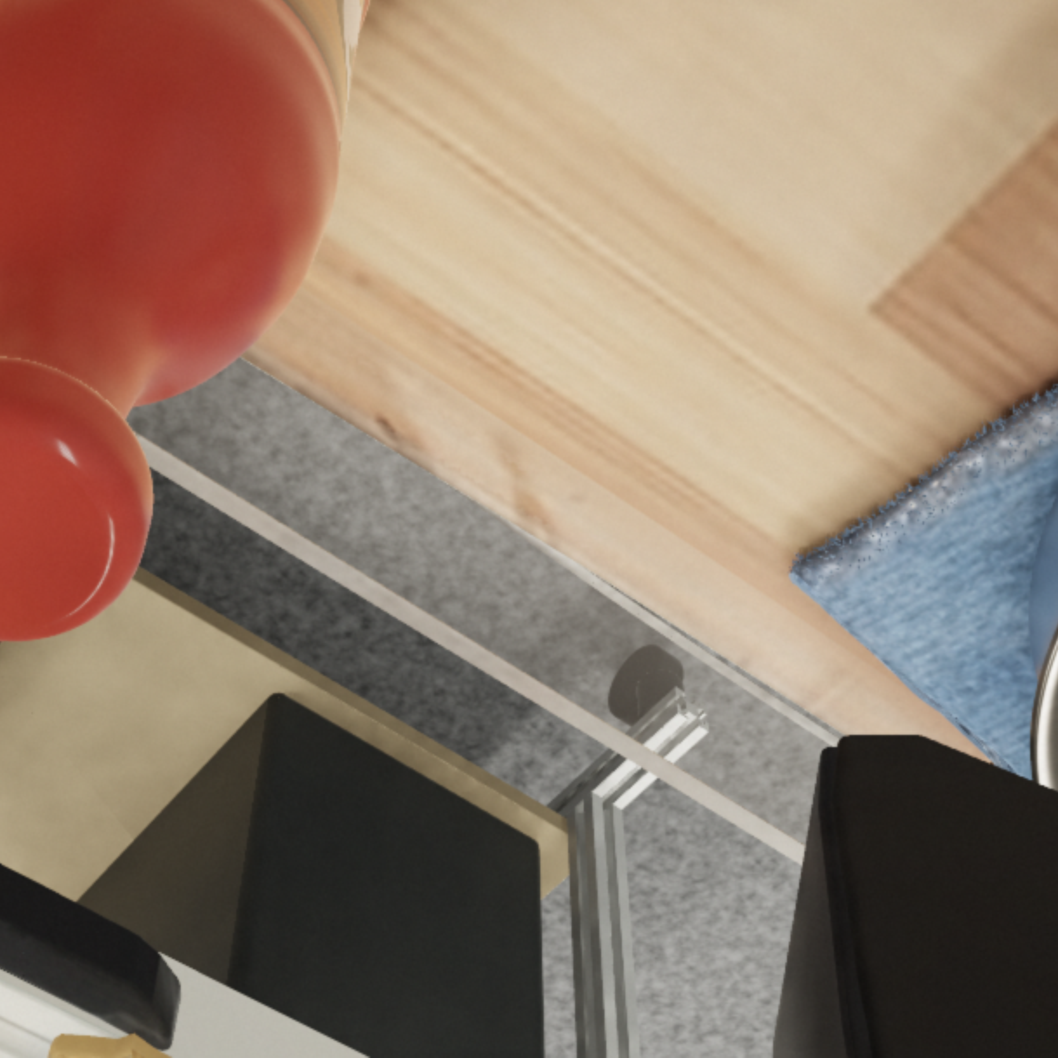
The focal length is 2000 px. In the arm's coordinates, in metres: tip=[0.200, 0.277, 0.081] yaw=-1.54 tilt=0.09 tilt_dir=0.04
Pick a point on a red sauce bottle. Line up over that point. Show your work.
Red sauce bottle: at (127, 221)
Where the gripper would land: (434, 3)
Error right in the picture ≈ -0.018 m
Error up in the picture ≈ 0.017 m, after correcting for the viewing angle (in raw pixels, the point is below the landing spot)
Picture right, in the arm's axes = (cos(yaw), sin(yaw)) = (cos(-1.54), sin(-1.54)) = (0.031, -1.000)
Picture up, in the arm's axes = (-sin(yaw), cos(yaw)) = (1.000, 0.031)
Move = error right × picture right + error up × picture up = -0.018 × (0.031, -1.000) + 0.017 × (1.000, 0.031) = (0.016, 0.019) m
Goal = tip + move = (0.200, 0.277) + (0.016, 0.019) = (0.216, 0.296) m
Distance to move = √(0.016² + 0.019²) = 0.025 m
Lined up already (within 0.02 m)? 0.025 ≥ 0.02, so no
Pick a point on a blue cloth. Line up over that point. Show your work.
Blue cloth: at (975, 532)
Where the gripper would land: (434, 3)
Error right in the picture ≈ 0.064 m
Error up in the picture ≈ -0.064 m
Picture right, in the arm's axes = (cos(yaw), sin(yaw)) = (cos(-1.54), sin(-1.54)) = (0.031, -1.000)
Picture up, in the arm's axes = (-sin(yaw), cos(yaw)) = (1.000, 0.031)
Move = error right × picture right + error up × picture up = 0.064 × (0.031, -1.000) + (-0.064) × (1.000, 0.031) = (-0.062, -0.066) m
Goal = tip + move = (0.200, 0.277) + (-0.062, -0.066) = (0.138, 0.211) m
Distance to move = √((-0.062)² + (-0.066)²) = 0.091 m
Lined up already (within 0.02 m)? 0.091 ≥ 0.02, so no
